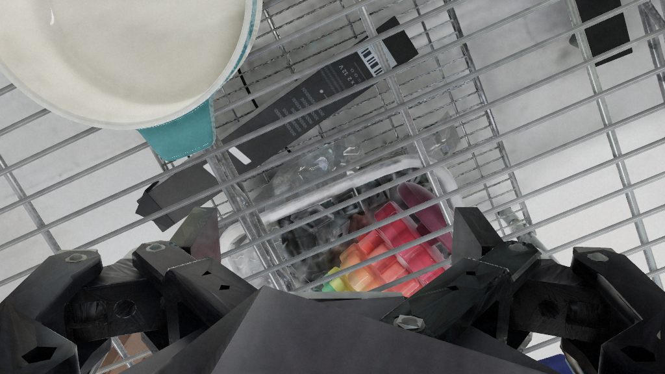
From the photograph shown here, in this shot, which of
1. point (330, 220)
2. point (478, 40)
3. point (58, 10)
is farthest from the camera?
point (478, 40)

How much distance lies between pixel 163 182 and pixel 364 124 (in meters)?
0.565

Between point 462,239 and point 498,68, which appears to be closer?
point 462,239

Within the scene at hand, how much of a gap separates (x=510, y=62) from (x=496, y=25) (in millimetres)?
753

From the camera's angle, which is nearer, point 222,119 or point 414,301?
point 414,301

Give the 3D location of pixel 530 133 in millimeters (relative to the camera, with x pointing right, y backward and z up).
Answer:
(372, -1039, 100)

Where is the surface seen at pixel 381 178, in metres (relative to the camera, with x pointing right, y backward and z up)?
(0.074, -0.833, 0.012)

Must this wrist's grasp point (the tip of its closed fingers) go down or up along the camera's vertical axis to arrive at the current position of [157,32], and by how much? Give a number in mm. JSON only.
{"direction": "up", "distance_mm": 96}

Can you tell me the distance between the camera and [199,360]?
2.60 inches

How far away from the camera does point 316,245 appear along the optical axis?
2.716 feet

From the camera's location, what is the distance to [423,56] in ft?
0.998

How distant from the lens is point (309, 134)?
1.043 m

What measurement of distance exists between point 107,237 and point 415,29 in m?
0.774

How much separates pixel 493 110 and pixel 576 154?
184 mm

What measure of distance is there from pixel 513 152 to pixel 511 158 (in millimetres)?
13

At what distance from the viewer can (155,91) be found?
30.7cm

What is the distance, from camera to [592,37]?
91.4 cm

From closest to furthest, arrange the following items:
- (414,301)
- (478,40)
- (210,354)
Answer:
(210,354) → (414,301) → (478,40)

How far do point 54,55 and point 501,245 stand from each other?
0.252 meters

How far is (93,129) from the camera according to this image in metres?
0.316

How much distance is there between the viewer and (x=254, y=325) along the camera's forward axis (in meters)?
0.063

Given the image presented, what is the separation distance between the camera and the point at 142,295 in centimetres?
14.3

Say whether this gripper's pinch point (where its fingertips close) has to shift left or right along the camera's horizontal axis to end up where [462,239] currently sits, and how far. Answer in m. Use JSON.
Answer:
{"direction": "right", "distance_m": 0.040}

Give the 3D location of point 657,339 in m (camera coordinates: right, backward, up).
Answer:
(0.061, -0.104, -0.029)

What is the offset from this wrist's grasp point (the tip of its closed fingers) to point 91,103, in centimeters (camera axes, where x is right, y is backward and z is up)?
(-12.2, -7.3, 5.5)

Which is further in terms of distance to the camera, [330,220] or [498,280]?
[330,220]

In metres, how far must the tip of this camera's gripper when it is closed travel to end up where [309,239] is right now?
0.625
